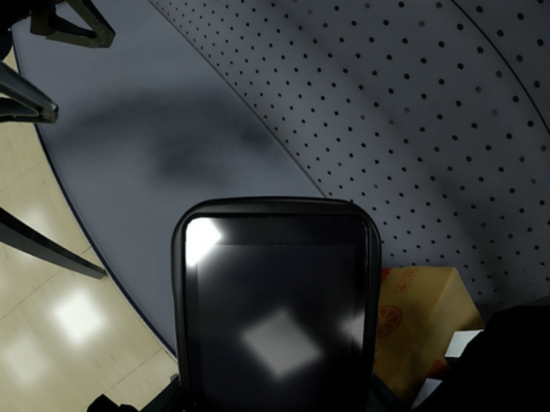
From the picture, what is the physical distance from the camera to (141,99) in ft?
1.055

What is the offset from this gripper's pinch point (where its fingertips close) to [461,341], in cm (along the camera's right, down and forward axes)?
(19.0, 6.4, 11.2)

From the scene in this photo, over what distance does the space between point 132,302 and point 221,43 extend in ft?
1.246

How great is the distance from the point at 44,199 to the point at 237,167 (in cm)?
138.6

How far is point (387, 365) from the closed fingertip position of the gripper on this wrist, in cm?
16.9

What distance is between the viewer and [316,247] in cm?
8.7

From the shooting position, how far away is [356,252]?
0.285 feet

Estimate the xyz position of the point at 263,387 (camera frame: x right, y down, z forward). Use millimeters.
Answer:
(-4, 64, 81)

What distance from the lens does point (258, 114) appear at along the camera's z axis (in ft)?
1.329

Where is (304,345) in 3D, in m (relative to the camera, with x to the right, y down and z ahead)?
(0.010, 0.047, 0.083)

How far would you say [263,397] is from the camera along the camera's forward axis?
0.081m

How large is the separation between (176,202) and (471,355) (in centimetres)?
31.3

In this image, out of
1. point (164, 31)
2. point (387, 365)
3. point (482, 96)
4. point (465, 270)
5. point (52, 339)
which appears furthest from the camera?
point (52, 339)

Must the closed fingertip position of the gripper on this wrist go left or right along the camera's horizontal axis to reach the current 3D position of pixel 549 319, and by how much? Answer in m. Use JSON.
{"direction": "right", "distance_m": 0.017}

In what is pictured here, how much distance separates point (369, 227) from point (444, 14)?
0.212 m

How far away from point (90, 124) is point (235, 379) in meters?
0.343

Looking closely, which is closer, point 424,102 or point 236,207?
point 236,207

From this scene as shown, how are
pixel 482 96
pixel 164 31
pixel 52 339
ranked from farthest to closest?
pixel 52 339, pixel 164 31, pixel 482 96

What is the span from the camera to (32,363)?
2.592 ft

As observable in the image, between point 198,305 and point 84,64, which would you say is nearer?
point 198,305

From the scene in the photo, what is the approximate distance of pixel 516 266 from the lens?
220 millimetres

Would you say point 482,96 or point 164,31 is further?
point 164,31

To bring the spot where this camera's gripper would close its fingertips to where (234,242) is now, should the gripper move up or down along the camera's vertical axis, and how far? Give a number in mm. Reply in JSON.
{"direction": "up", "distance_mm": 62}

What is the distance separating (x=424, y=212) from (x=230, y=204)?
0.281 m

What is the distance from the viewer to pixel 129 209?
10.78 inches

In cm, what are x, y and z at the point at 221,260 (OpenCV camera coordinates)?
(-1.7, 1.8, 8.7)

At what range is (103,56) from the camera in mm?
318
